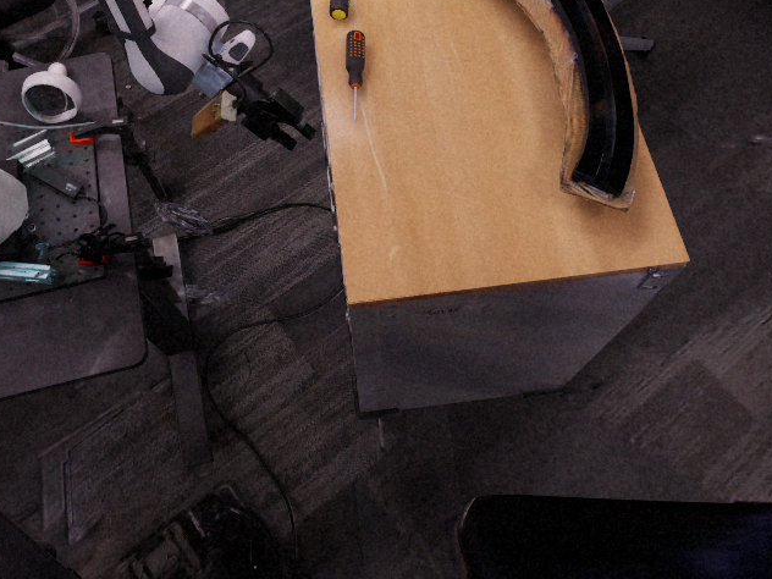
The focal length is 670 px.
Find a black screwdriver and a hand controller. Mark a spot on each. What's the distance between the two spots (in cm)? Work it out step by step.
Black screwdriver: at (352, 60), depth ≈ 101.9 cm
Hand controller: at (55, 89), depth ≈ 116.0 cm
Difference in the image plane ≈ 51.3 cm
Depth difference = 116.0 − 101.9 = 14.1 cm
Straight-line distance = √(difference in the image plane² + depth difference²) = √(51.3² + 14.1²) = 53.2 cm
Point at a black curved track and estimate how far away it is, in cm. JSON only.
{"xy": [596, 143], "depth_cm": 89.1}
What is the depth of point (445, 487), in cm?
159.3
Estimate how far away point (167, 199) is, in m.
1.967
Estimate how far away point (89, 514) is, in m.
1.586
